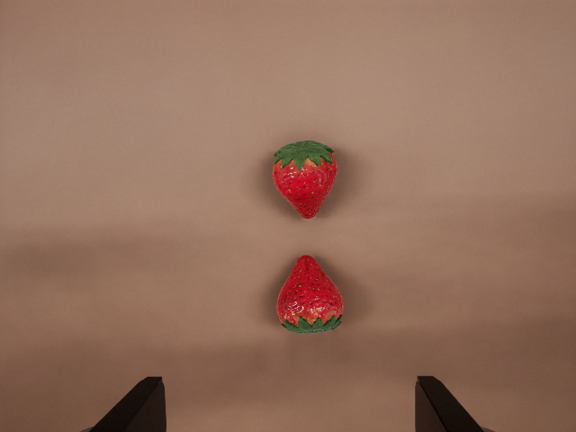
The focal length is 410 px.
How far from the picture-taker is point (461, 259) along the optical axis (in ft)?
0.723

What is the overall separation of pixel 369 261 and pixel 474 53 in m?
0.119

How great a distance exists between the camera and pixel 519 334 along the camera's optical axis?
0.737 ft

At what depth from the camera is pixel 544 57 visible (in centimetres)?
20.6

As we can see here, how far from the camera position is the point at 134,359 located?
235 mm

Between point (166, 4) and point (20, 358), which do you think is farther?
point (20, 358)

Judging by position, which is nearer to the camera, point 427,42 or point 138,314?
point 427,42

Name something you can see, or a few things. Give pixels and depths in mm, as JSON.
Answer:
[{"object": "red strawberry", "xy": [310, 300], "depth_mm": 194}]

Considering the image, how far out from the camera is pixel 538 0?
0.664 ft

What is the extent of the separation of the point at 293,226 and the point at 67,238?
12.6cm

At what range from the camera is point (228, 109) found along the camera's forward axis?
215mm

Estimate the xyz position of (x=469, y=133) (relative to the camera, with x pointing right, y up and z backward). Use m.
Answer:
(0.094, 0.043, -0.212)

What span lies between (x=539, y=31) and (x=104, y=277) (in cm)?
26.2

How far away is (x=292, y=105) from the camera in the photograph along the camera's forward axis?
0.700 ft

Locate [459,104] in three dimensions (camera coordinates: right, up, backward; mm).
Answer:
(88, 57, -210)

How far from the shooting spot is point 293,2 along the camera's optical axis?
20.7 cm

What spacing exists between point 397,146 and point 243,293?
0.115 m

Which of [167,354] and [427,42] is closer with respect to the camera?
[427,42]
